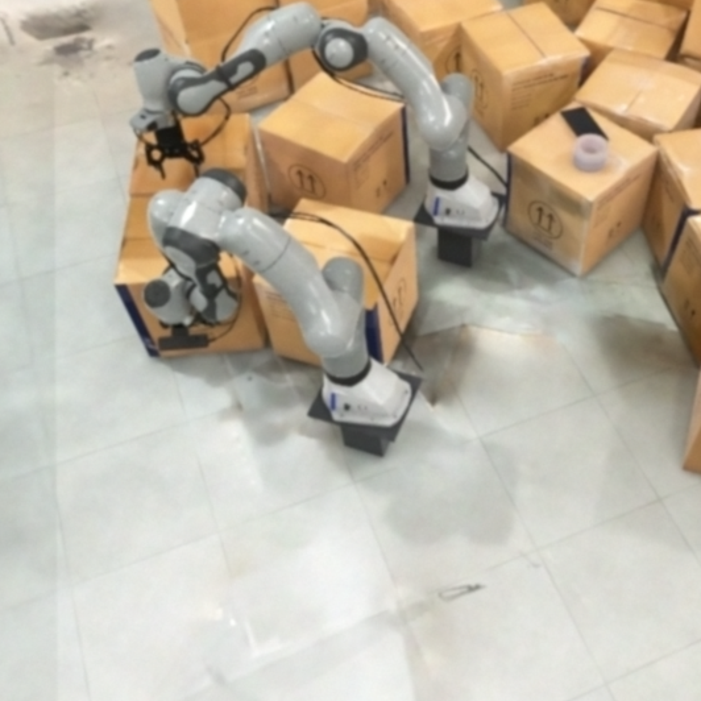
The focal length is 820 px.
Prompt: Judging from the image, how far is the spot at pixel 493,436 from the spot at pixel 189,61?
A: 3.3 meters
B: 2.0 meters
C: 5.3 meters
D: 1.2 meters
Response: D

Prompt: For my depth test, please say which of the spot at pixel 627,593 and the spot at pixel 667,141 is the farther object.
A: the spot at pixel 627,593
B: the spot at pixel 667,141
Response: B

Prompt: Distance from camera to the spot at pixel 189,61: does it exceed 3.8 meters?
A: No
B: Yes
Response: A

